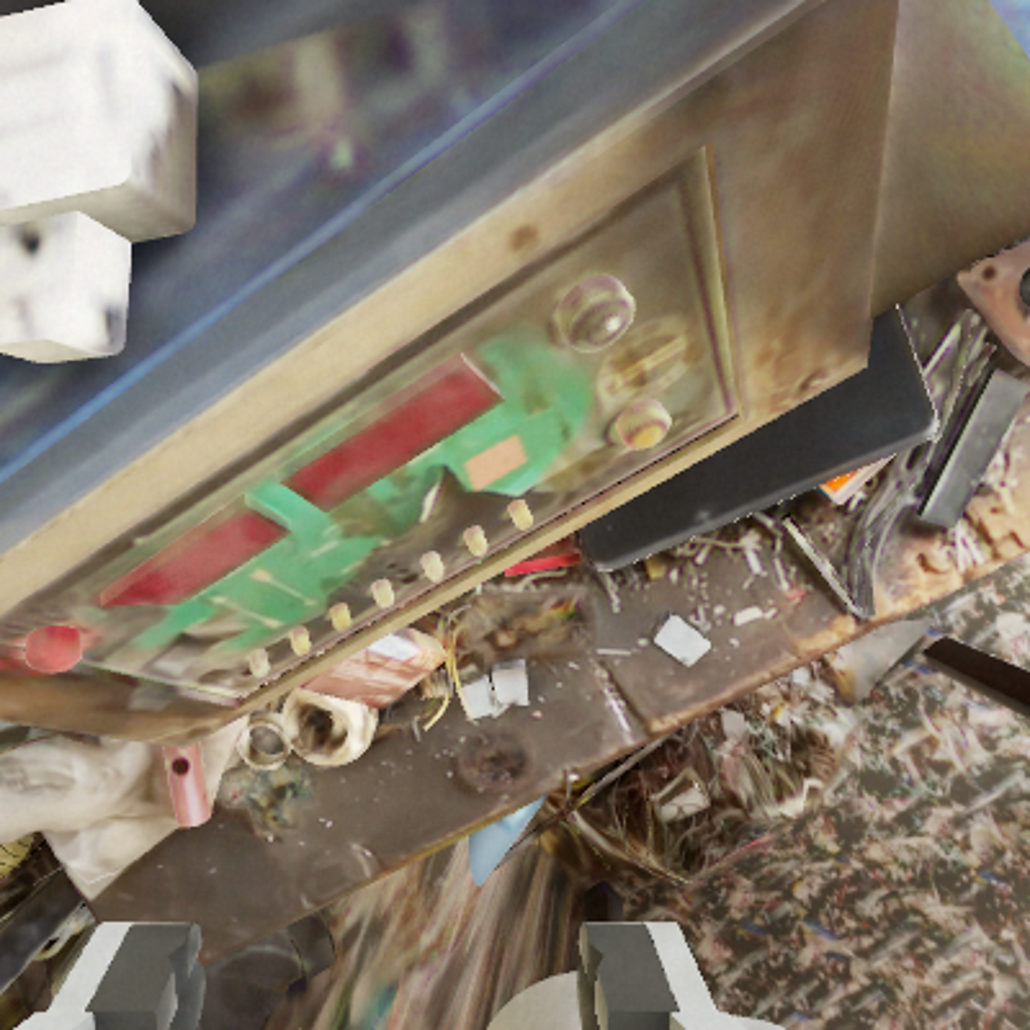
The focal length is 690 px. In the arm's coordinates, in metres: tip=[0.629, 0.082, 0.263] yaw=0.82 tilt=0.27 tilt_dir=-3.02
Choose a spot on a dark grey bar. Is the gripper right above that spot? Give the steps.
Dark grey bar: at (992, 410)
Going straight down, the gripper lands at: (519, 627)
Gap right in the image ≈ 0.211 m
Gap up in the image ≈ 0.108 m
Image right, in the arm's axes = (cos(yaw), sin(yaw)) = (cos(0.82), sin(0.82)) = (0.682, 0.731)
Image up, in the arm's axes = (-sin(yaw), cos(yaw)) = (-0.731, 0.682)
Move = gap right × image right + gap up × image up = 0.211 × (0.682, 0.731) + 0.108 × (-0.731, 0.682) = (0.065, 0.228) m
New position = tip + move = (0.629, 0.082) + (0.065, 0.228) = (0.694, 0.310) m
Distance to move = √(0.065² + 0.228²) = 0.237 m
Lined up (within 0.02 m)? 0.237 ≥ 0.02, so no
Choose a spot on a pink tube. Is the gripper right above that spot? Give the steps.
Pink tube: at (184, 768)
Going straight down, the gripper lands at: (519, 627)
Gap right in the image ≈ -0.166 m
Gap up in the image ≈ -0.070 m
Image right, in the arm's axes = (cos(yaw), sin(yaw)) = (cos(0.82), sin(0.82)) = (0.682, 0.731)
Image up, in the arm's axes = (-sin(yaw), cos(yaw)) = (-0.731, 0.682)
Move = gap right × image right + gap up × image up = -0.166 × (0.682, 0.731) + (-0.070) × (-0.731, 0.682) = (-0.062, -0.169) m
New position = tip + move = (0.629, 0.082) + (-0.062, -0.169) = (0.567, -0.087) m
Distance to move = √((-0.062)² + (-0.169)²) = 0.180 m
Lined up (within 0.02 m)? 0.180 ≥ 0.02, so no
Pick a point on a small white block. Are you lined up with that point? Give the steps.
Small white block: at (688, 650)
Going straight down, the gripper lands at: (519, 627)
Gap right in the image ≈ 0.084 m
Gap up in the image ≈ -0.008 m
Image right, in the arm's axes = (cos(yaw), sin(yaw)) = (cos(0.82), sin(0.82)) = (0.682, 0.731)
Image up, in the arm's axes = (-sin(yaw), cos(yaw)) = (-0.731, 0.682)
Move = gap right × image right + gap up × image up = 0.084 × (0.682, 0.731) + (-0.008) × (-0.731, 0.682) = (0.063, 0.056) m
New position = tip + move = (0.629, 0.082) + (0.063, 0.056) = (0.692, 0.138) m
Distance to move = √(0.063² + 0.056²) = 0.084 m
Lined up (within 0.02 m)? 0.084 ≥ 0.02, so no
